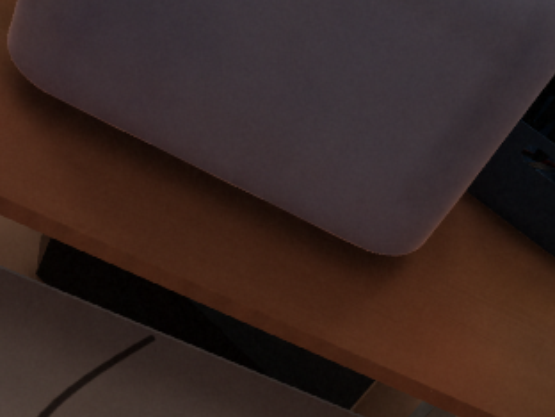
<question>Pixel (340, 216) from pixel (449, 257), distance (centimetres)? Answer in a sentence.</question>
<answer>Pixel (340, 216) and pixel (449, 257) sit about 14.6 cm from each other.</answer>
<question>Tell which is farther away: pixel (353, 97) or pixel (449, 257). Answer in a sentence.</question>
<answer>For pixel (353, 97) versus pixel (449, 257), the deeper object is pixel (449, 257).</answer>
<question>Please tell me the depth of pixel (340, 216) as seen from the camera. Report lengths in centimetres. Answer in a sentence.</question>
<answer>Looking through the camera, pixel (340, 216) is about 61.3 cm away.</answer>
